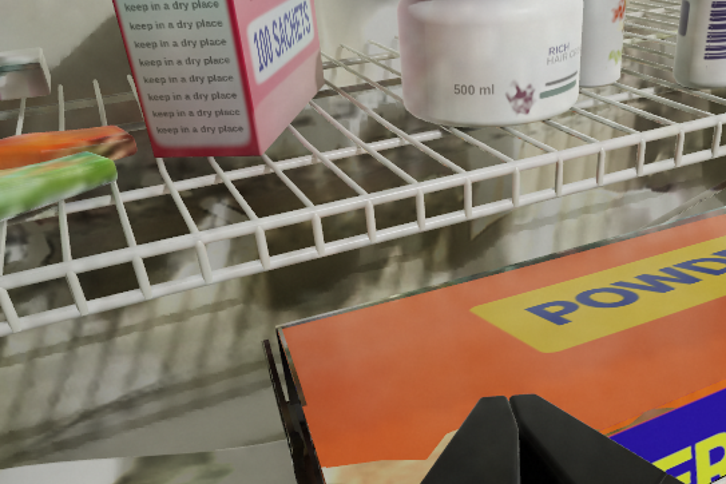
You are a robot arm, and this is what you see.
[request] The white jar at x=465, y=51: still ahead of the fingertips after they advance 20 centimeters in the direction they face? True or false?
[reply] true
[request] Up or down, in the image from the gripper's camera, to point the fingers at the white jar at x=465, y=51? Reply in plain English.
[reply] Up in the wrist-cam view.
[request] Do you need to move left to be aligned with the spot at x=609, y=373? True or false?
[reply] false
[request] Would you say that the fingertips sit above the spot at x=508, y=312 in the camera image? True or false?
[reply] False.
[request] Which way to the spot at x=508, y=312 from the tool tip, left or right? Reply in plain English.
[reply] Looks like right.
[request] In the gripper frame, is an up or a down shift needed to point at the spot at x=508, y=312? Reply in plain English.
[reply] It's down in the gripper's frame.
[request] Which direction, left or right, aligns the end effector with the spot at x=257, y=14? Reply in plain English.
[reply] Left!
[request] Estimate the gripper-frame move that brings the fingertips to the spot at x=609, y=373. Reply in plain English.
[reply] Move the gripper 3.3 centimeters right, 2.0 centimeters down and 6.2 centimeters forward.
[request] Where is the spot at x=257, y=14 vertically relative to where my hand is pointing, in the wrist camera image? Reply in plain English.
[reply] Around 7.2 centimeters up, I think.
